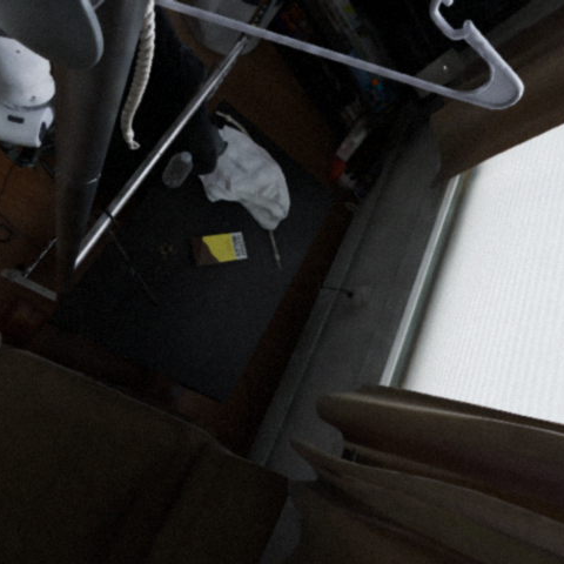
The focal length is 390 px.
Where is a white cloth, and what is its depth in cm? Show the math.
Pixel: (247, 166)
Opposite edges: (237, 202), (265, 149)
Size in pixels = √((265 − 237)² + (202 − 149)²) = 60 px
Physical size ≈ 22.2 cm
Depth = focal length × physical size / size in pixels = 390 × 22.2 / 60 = 144.3 cm
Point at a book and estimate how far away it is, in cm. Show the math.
Pixel: (225, 249)
Opposite edges: (192, 252), (244, 244)
Size in pixels = √((244 − 192)² + (252 − 244)²) = 53 px
Physical size ≈ 17.3 cm
Depth = focal length × physical size / size in pixels = 390 × 17.3 / 53 = 127.3 cm
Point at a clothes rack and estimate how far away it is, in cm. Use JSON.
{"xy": [69, 40], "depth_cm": 8.7}
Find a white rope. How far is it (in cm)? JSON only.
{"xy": [149, 15], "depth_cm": 35.1}
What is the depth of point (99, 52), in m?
0.090
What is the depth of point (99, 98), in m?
0.159
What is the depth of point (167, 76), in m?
1.078
